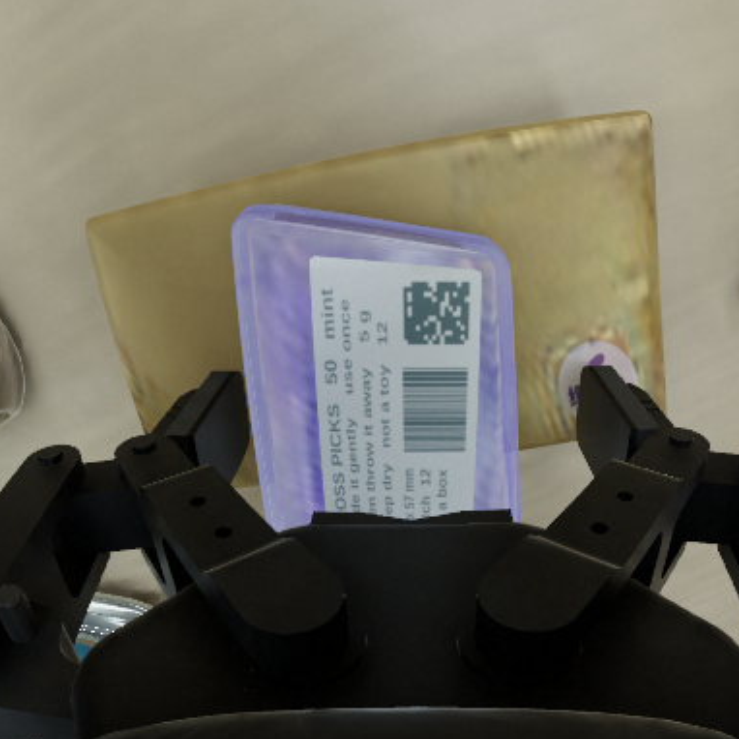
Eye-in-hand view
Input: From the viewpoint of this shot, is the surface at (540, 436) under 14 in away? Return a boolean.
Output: true
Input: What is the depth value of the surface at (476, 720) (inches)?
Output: 1.2 in
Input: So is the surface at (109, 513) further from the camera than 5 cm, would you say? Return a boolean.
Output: true
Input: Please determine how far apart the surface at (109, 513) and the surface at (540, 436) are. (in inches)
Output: 4.6 in
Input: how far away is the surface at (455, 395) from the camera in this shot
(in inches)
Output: 5.2 in
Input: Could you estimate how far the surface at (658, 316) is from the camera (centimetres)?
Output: 15.3 cm
